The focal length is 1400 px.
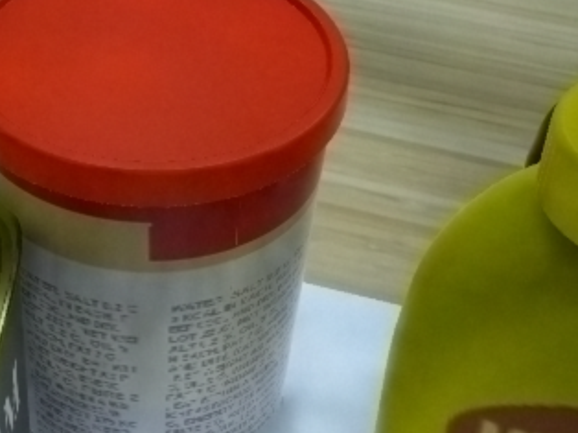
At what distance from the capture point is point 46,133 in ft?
0.998

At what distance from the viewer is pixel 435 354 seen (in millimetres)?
260

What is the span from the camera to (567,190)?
0.240 m

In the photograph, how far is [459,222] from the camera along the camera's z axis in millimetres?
266

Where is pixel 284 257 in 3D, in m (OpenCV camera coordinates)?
(-0.001, 0.010, 0.338)

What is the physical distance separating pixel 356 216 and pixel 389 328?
0.333ft

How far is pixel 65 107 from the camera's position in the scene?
31.2 cm

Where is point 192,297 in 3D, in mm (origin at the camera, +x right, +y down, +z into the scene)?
(-22, 19, 326)

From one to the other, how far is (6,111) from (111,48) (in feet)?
0.112

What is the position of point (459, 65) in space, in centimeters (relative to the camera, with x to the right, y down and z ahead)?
(7.2, -6.4, 60.0)

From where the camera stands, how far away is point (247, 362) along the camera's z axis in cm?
35.4

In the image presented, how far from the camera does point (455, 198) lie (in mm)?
533

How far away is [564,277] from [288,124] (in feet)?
0.293

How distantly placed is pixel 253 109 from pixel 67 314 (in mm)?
67

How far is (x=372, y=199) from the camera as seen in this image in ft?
1.734

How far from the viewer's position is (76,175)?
296mm
